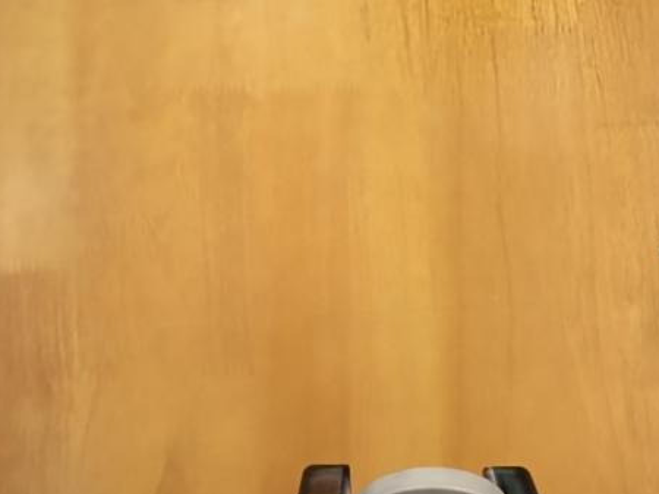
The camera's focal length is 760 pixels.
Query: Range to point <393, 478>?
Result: 8.5 centimeters
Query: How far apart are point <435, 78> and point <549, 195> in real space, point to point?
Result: 7.6 centimeters
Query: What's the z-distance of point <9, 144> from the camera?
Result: 36.1 centimeters
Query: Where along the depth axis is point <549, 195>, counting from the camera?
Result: 33.8 centimeters
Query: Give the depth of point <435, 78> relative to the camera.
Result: 35.4 centimeters
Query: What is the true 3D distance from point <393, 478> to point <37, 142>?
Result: 31.8 centimeters
